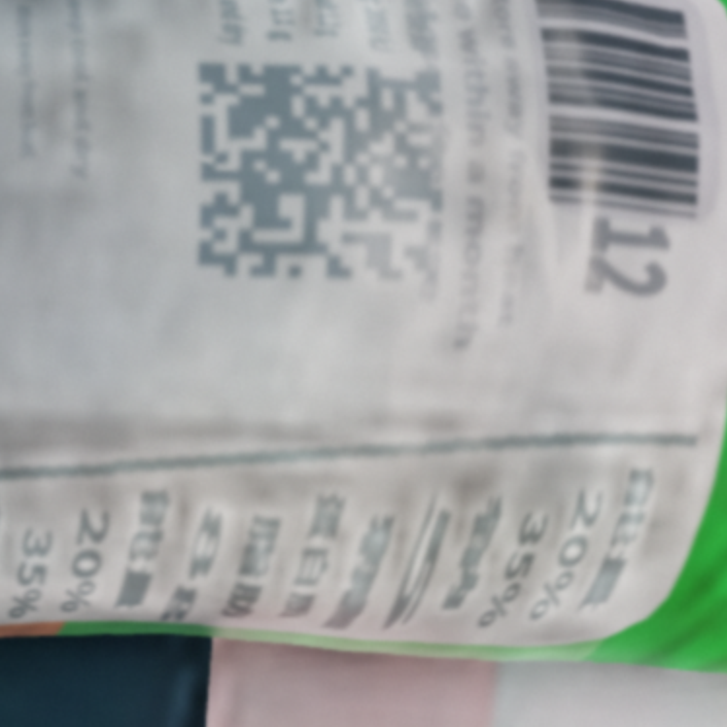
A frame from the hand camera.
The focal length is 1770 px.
Question: How much distance separates the camera from the spot at 242,154? Don't use digits.
Answer: Twenty centimetres.

Question: closer one? the spot at 166,632 / the spot at 173,187
Answer: The spot at 173,187.

Question: How far from the camera would you say the spot at 726,28 is? Don't use digits.
Answer: Twenty-two centimetres.

Question: How far apart, point to point, are the spot at 726,28 and the spot at 290,226? Don't use digits.
Answer: Six centimetres.

